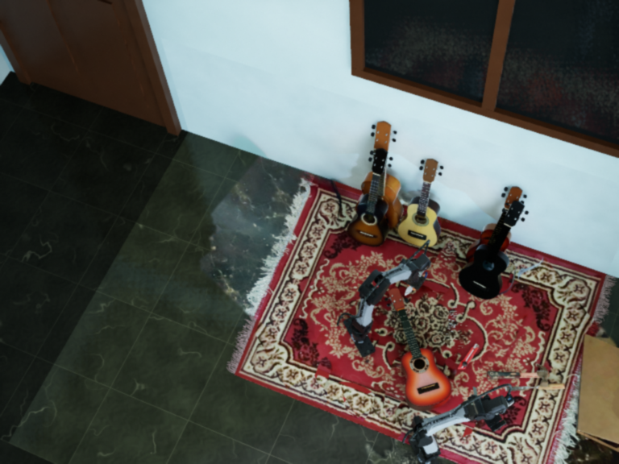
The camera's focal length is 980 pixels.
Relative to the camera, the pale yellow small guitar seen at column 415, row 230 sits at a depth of 15.1 feet.
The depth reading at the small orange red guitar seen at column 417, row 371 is 14.1 feet.
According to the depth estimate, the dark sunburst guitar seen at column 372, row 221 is 15.2 feet from the camera.
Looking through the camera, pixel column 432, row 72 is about 12.4 feet away.
